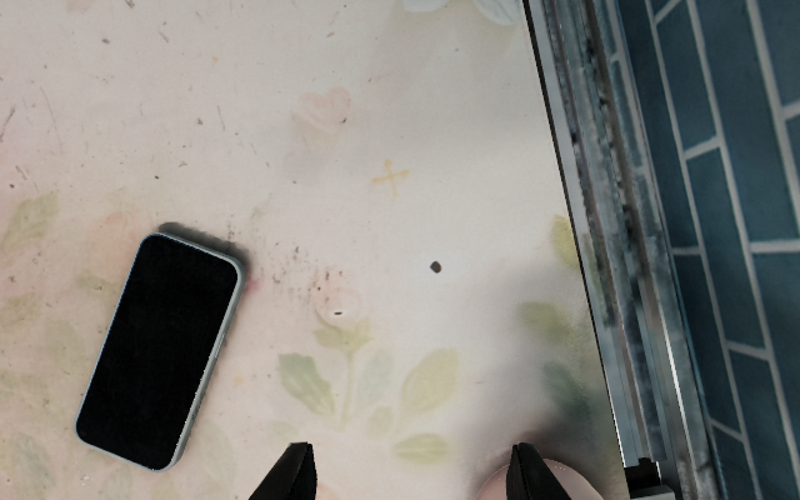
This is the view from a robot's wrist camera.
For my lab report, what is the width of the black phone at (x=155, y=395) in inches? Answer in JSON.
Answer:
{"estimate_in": 2.7}
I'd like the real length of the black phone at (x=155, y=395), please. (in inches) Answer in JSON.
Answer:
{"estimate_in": 5.7}
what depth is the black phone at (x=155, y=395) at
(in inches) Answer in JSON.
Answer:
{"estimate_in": 11.5}
